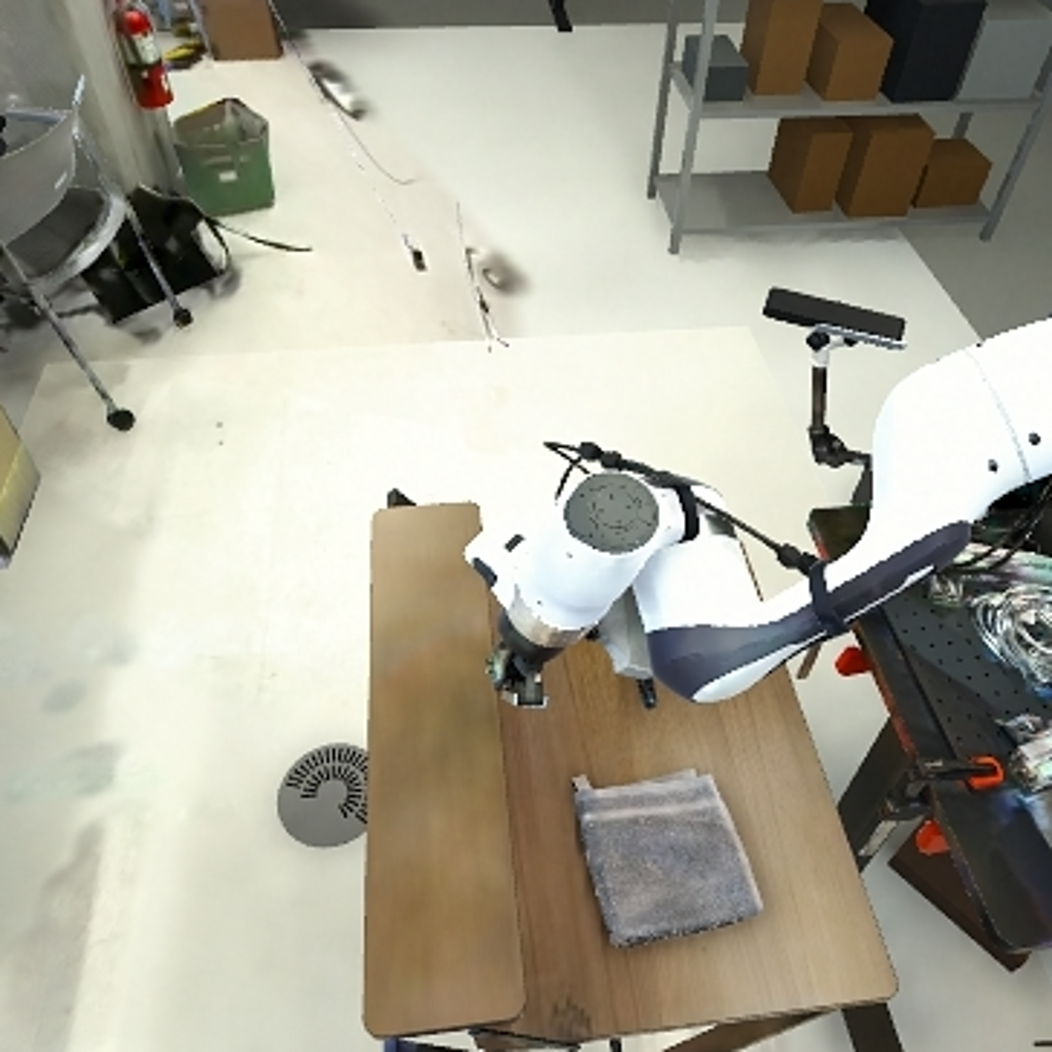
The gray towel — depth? 39.8 in
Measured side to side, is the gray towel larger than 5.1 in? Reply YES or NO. YES
